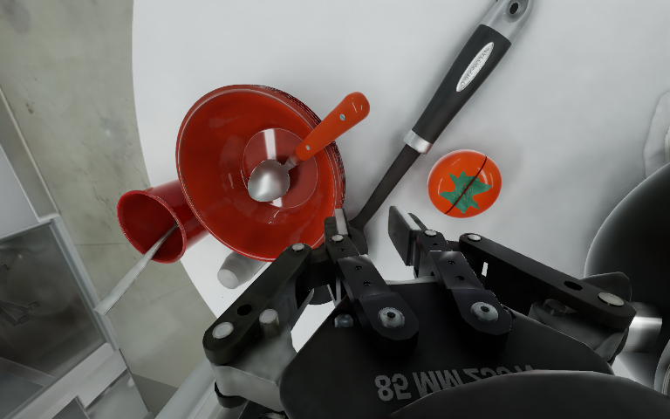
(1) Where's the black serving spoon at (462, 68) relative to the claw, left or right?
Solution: My answer: right.
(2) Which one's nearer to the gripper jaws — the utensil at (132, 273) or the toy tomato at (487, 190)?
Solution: The toy tomato sits closer.
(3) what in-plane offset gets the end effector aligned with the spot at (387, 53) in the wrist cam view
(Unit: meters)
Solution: Needs 0.035 m right and 0.109 m up to point at the spot at (387, 53).
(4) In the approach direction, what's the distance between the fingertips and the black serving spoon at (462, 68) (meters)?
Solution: Still 0.065 m.
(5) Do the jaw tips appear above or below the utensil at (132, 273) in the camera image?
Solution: The jaw tips appear above the utensil at (132, 273) in the camera image.
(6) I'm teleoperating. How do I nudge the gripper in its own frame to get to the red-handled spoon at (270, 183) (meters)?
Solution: In the end effector's own frame, reaching the red-handled spoon at (270, 183) takes a move of 0.081 m left, 0.013 m down and 0.129 m forward.
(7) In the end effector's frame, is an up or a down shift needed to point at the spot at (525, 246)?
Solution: In the end effector's frame, pointing straight at the spot at (525, 246) requires the gripper to move down.
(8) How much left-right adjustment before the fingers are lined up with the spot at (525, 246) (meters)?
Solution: 0.176 m right, roughly.
